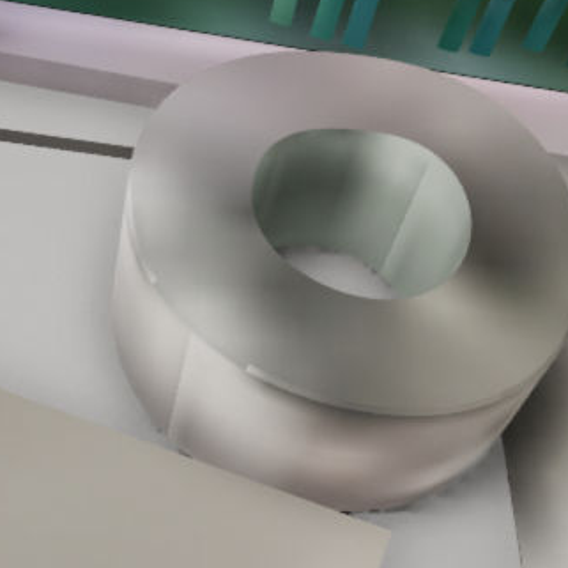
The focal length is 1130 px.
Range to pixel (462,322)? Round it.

6 inches.

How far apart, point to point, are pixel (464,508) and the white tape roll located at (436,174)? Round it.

2 inches.

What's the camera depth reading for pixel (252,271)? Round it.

6 inches.

